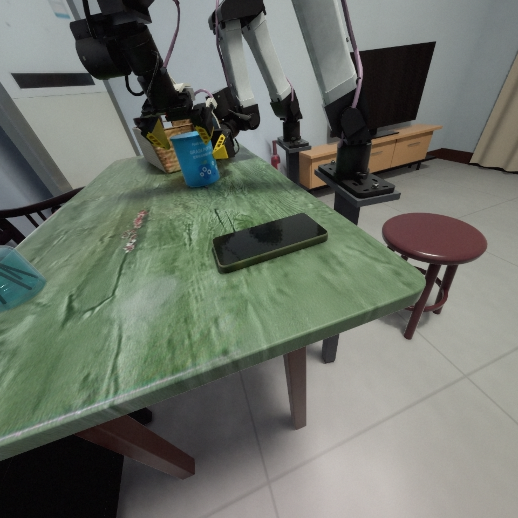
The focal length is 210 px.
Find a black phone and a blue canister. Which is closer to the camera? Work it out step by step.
Black phone: at (260, 240), depth ~ 31.0 cm
Blue canister: at (201, 161), depth ~ 54.2 cm
Depths: 31.0 < 54.2
Answer: black phone
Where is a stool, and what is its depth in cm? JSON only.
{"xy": [397, 232], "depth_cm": 81.6}
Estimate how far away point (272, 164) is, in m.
1.92
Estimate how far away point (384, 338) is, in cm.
96.5
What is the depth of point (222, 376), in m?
0.20
